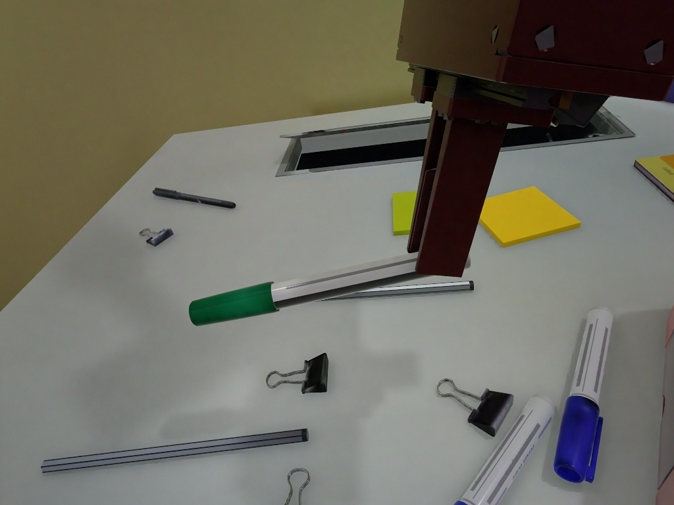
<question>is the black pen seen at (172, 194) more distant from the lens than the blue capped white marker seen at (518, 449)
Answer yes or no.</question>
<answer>Yes.</answer>
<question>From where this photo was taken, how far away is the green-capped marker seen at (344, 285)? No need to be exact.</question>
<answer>Approx. 8 in.</answer>
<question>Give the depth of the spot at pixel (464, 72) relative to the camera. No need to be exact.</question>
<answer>Approx. 5 in.</answer>
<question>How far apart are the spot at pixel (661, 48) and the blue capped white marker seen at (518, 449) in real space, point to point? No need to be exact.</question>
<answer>Approx. 8 in.</answer>
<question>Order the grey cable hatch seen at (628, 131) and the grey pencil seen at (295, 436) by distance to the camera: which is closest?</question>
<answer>The grey pencil.</answer>
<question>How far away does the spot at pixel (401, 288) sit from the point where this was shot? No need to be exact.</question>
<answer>Approx. 14 in.</answer>
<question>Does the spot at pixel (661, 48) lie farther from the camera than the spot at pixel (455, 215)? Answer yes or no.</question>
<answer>No.</answer>
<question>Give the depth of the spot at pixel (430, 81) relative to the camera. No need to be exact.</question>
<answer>Approx. 7 in.</answer>
